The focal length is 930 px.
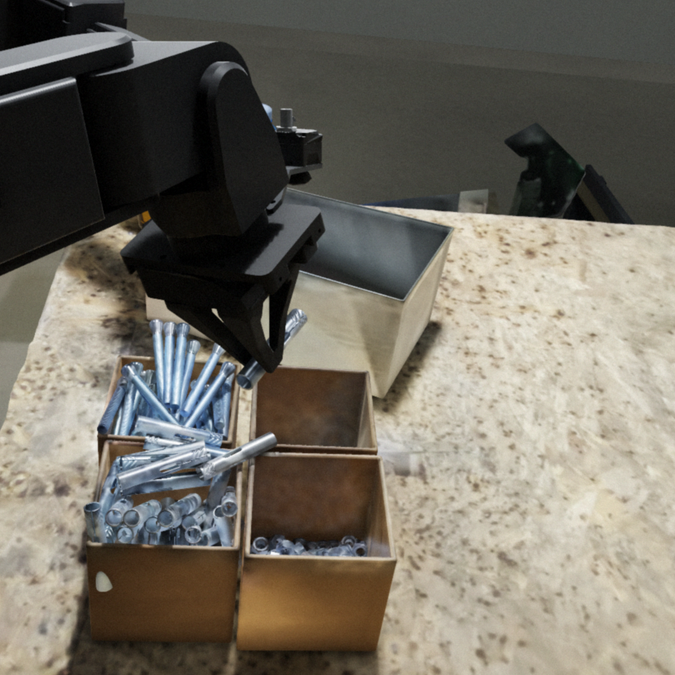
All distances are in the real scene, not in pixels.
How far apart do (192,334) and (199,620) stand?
0.414 metres

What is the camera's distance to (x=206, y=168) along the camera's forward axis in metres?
0.454

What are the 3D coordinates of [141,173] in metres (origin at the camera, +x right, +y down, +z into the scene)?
(-0.088, -0.074, 0.417)

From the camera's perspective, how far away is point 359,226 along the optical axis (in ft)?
3.638

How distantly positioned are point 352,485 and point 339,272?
416mm

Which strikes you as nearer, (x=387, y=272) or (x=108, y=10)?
(x=108, y=10)

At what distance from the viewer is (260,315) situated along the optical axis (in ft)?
1.713

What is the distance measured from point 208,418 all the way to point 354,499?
0.478ft

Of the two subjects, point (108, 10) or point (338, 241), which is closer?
point (108, 10)

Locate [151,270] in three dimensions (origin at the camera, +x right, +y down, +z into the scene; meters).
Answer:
(-0.104, -0.037, 0.517)

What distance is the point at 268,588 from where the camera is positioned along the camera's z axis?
2.276 ft

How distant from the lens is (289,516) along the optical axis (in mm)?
805

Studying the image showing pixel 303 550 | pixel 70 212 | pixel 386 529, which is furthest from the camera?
pixel 303 550

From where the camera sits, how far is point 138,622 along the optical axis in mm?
718

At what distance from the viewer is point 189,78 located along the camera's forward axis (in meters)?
0.434

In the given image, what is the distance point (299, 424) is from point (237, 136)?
18.90 inches

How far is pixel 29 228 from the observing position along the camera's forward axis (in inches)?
14.67
